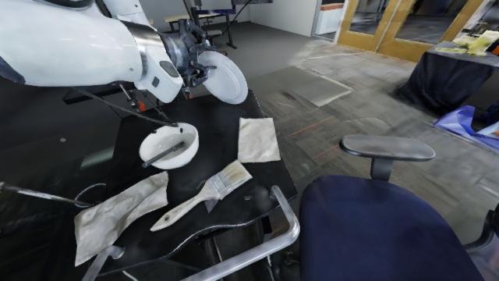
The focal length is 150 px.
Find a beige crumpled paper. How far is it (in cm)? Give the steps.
Location: (259, 143)
Endpoints: (238, 140), (276, 140)
Span in pixels = 276 − 238 = 38 px
Physical span ≈ 10.5 cm
Distance = focal length × physical span ÷ span in pixels = 150 × 10.5 ÷ 38 = 41.4 cm
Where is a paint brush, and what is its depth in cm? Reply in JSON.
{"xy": [209, 190], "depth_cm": 30.2}
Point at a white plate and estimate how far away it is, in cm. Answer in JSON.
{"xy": [227, 87], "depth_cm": 47.7}
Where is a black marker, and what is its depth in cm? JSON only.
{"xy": [162, 154], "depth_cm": 31.5}
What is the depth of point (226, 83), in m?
0.47
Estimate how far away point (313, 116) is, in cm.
160.1
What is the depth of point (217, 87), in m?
0.50
